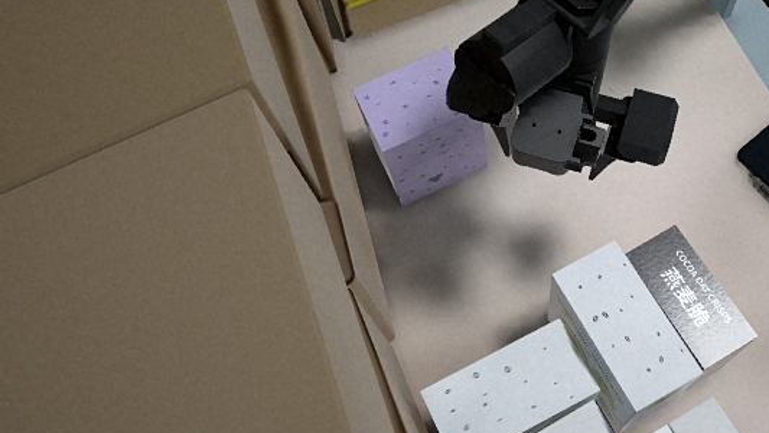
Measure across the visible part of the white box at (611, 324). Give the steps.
True span ≈ 15.8 cm
Edge pixels: (574, 261), (662, 408)
Span in the image = √((662 − 574)² + (408 − 261)²) = 171 px
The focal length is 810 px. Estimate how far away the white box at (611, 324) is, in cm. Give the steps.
Distance = focal length × true span ÷ span in the image = 810 × 15.8 ÷ 171 = 74.8 cm
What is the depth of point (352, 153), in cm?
97.1
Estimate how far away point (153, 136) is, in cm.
50.3
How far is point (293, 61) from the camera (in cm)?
75.8
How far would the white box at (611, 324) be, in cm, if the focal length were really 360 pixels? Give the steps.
Distance = focal length × true span ÷ span in the image = 360 × 15.8 ÷ 171 = 33.3 cm
